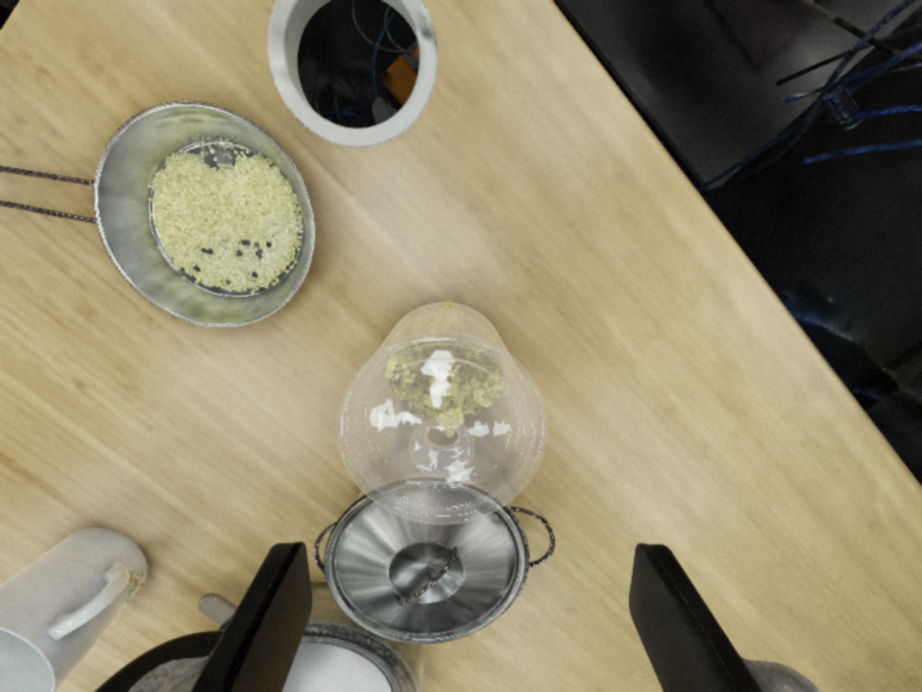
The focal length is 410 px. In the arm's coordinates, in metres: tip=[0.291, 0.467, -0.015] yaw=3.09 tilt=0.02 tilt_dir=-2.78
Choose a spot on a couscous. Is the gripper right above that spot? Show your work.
Couscous: at (185, 213)
Spot straight below the gripper: (464, 446)
Offset right in the image ~ -0.164 m
Offset up in the image ~ 0.094 m
Image right, in the arm's axes = (cos(yaw), sin(yaw)) = (cos(3.09), sin(3.09)) = (-0.999, 0.052)
Image up, in the arm's axes = (-sin(yaw), cos(yaw)) = (-0.052, -0.999)
Move = offset right * image right + offset up * image up = -0.164 * (-0.999, 0.052) + 0.094 * (-0.052, -0.999) = (0.159, -0.102) m
Goal = tip + move = (0.291, 0.467) + (0.159, -0.102) = (0.450, 0.365) m
Distance to move = sqrt(0.159**2 + (-0.102)**2) = 0.189 m
Lined up (within 0.02 m)? 0.189 >= 0.02, so no
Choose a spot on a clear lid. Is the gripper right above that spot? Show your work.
Clear lid: at (414, 452)
Spot straight below the gripper: (464, 446)
Offset right in the image ~ -0.020 m
Offset up in the image ~ -0.002 m
Image right, in the arm's axes = (cos(yaw), sin(yaw)) = (cos(3.09), sin(3.09)) = (-0.999, 0.052)
Image up, in the arm's axes = (-sin(yaw), cos(yaw)) = (-0.052, -0.999)
Move = offset right * image right + offset up * image up = -0.020 * (-0.999, 0.052) + (-0.002) * (-0.052, -0.999) = (0.020, 0.001) m
Goal = tip + move = (0.291, 0.467) + (0.020, 0.001) = (0.311, 0.468) m
Distance to move = sqrt(0.020**2 + 0.001**2) = 0.02002 m
Lined up (within 0.02 m)? 0.02002 >= 0.02, so no
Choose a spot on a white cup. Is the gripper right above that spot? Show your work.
White cup: at (55, 601)
Spot straight below the gripper: (464, 446)
Offset right in the image ~ -0.250 m
Offset up in the image ~ -0.136 m
Image right, in the arm's axes = (cos(yaw), sin(yaw)) = (cos(3.09), sin(3.09)) = (-0.999, 0.052)
Image up, in the arm's axes = (-sin(yaw), cos(yaw)) = (-0.052, -0.999)
Move = offset right * image right + offset up * image up = -0.250 * (-0.999, 0.052) + (-0.136) * (-0.052, -0.999) = (0.257, 0.123) m
Goal = tip + move = (0.291, 0.467) + (0.257, 0.123) = (0.548, 0.590) m
Distance to move = sqrt(0.257**2 + 0.123**2) = 0.285 m
Lined up (within 0.02 m)? 0.285 >= 0.02, so no
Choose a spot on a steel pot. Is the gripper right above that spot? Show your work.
Steel pot: at (543, 520)
Spot straight below the gripper: (464, 446)
Offset right in the image ~ 0.052 m
Offset up in the image ~ -0.094 m
Image right, in the arm's axes = (cos(yaw), sin(yaw)) = (cos(3.09), sin(3.09)) = (-0.999, 0.052)
Image up, in the arm's axes = (-sin(yaw), cos(yaw)) = (-0.052, -0.999)
Move = offset right * image right + offset up * image up = 0.052 * (-0.999, 0.052) + (-0.094) * (-0.052, -0.999) = (-0.047, 0.097) m
Goal = tip + move = (0.291, 0.467) + (-0.047, 0.097) = (0.244, 0.564) m
Distance to move = sqrt((-0.047)**2 + 0.097**2) = 0.108 m
Lined up (within 0.02 m)? 0.108 >= 0.02, so no
